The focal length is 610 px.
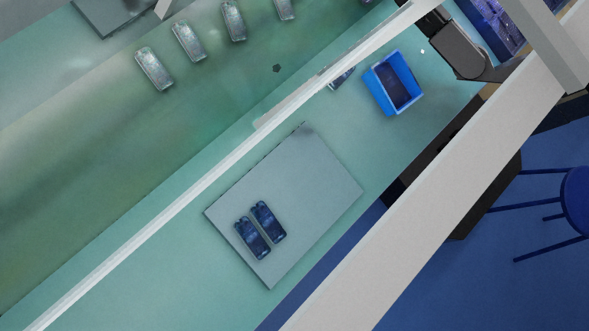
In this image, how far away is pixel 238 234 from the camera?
4.941 feet

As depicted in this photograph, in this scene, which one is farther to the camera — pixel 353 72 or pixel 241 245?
pixel 353 72

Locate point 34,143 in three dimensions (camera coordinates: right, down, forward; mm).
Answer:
(-595, -50, 1385)

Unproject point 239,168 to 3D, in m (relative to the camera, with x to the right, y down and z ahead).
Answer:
(-0.142, 0.009, 1.571)

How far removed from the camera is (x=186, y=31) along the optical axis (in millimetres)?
1589

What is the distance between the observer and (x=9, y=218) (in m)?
1.33

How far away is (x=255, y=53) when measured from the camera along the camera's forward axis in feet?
5.50

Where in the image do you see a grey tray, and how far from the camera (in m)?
(324,188), 1.645 m

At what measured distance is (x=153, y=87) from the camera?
1.53 m

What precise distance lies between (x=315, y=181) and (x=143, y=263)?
0.50m

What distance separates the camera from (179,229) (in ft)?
4.83

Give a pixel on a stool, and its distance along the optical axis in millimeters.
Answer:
[574,186], 2491 millimeters

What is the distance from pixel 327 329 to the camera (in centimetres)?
64.2

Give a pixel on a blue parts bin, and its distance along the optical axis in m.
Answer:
(397, 64), 1.816 m

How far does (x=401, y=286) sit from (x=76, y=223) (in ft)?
3.06

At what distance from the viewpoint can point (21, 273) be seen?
4.318 ft

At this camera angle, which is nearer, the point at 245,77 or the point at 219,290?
the point at 219,290

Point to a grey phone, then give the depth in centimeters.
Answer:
(236, 18), 166.0 centimeters

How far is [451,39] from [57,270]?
1.14 m

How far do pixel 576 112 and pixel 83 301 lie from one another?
5.093ft

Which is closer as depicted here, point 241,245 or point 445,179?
point 445,179
